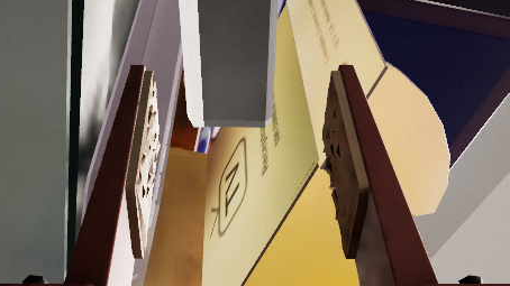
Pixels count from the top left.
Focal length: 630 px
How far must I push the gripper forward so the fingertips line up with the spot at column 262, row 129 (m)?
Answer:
0.205
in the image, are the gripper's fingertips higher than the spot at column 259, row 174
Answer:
yes
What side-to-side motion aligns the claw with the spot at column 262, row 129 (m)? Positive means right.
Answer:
0.023
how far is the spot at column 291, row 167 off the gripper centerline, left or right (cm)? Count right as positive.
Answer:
3.4
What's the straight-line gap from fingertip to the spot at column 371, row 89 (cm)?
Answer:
14.9
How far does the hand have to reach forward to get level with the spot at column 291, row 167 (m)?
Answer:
0.132
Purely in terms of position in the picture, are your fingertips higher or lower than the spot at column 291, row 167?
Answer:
higher
